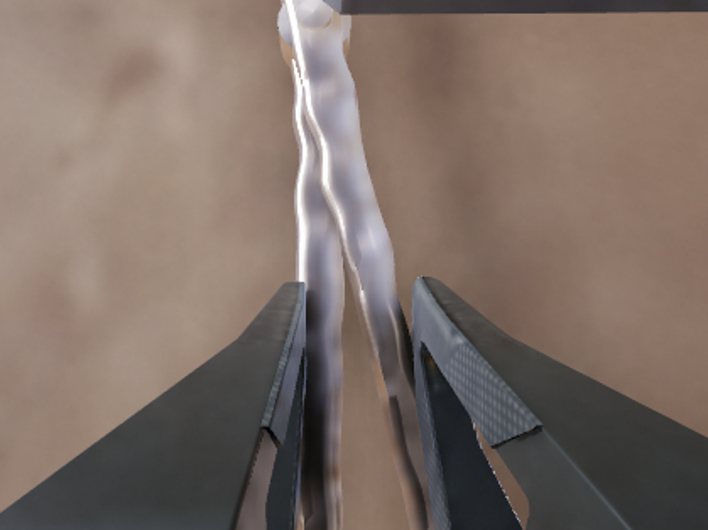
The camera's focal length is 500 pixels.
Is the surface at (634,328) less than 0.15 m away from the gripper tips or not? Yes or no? Yes
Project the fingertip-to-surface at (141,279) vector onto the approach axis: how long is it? Still 0.036 m.
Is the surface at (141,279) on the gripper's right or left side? The answer is left.
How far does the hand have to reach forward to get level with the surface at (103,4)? It's 0.101 m.
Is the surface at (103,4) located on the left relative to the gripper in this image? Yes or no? Yes
